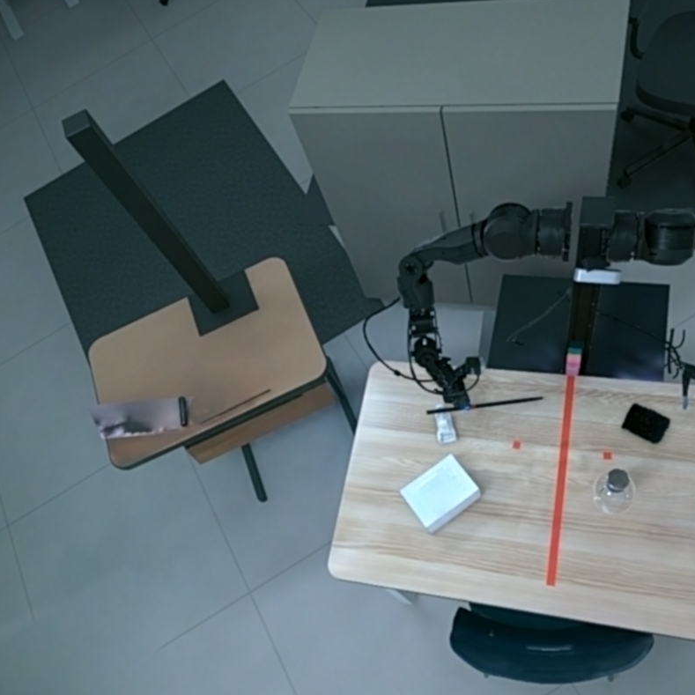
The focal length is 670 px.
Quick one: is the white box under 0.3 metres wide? Yes.
